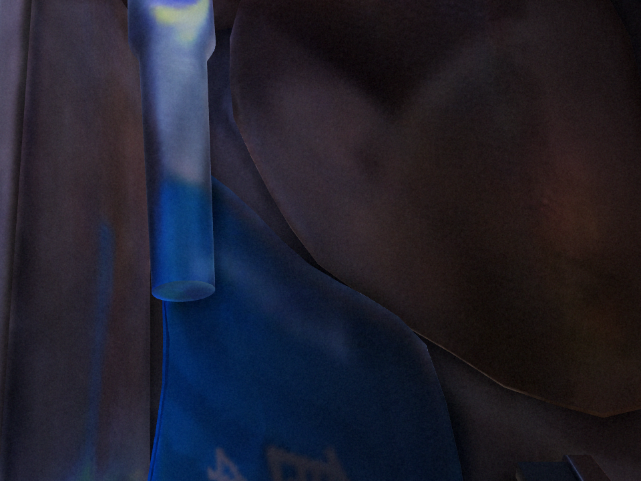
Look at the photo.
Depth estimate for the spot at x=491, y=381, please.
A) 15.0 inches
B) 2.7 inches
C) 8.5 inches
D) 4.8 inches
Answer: C
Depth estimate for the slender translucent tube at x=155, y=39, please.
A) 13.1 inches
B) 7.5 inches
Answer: B
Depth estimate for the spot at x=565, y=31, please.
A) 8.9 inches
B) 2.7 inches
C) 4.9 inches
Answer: A
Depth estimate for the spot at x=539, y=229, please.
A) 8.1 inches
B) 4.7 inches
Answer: A
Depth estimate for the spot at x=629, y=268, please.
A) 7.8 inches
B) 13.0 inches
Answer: A
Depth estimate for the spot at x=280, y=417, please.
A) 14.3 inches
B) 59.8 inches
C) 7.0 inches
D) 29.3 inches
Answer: C
